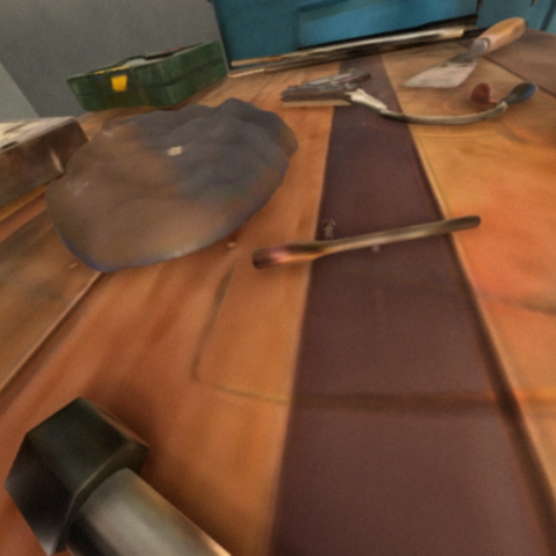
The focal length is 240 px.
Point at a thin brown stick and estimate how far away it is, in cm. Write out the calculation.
Position in the image: (304, 254)
Edge pixels: (252, 260), (480, 219)
Span in pixels = √((480 - 252)² + (260 - 219)²) = 232 px
True span ≈ 8.5 cm
Distance from the camera = focal length · true span / span in pixels = 240 · 8.5 / 232 = 8.8 cm
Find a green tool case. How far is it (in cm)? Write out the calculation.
Position in the image: (105, 90)
Edge pixels: (75, 96), (225, 66)
Span in pixels = √((225 - 75)² + (96 - 66)²) = 153 px
True span ≈ 20.9 cm
Distance from the camera = focal length · true span / span in pixels = 240 · 20.9 / 153 = 32.8 cm
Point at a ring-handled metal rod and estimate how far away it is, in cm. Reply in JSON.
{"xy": [83, 514], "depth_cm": 4.1}
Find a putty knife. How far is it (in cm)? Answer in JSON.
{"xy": [495, 39], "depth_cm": 22.2}
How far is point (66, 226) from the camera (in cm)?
10.9
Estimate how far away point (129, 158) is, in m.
0.118
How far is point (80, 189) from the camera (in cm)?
11.0
